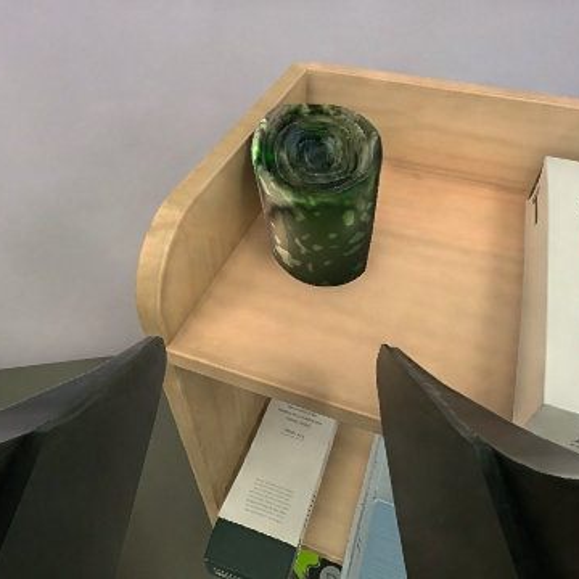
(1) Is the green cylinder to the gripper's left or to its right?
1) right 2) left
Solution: 1
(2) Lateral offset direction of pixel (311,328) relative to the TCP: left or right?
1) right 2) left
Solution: 1
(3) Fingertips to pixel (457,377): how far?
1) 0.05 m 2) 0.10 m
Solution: 2
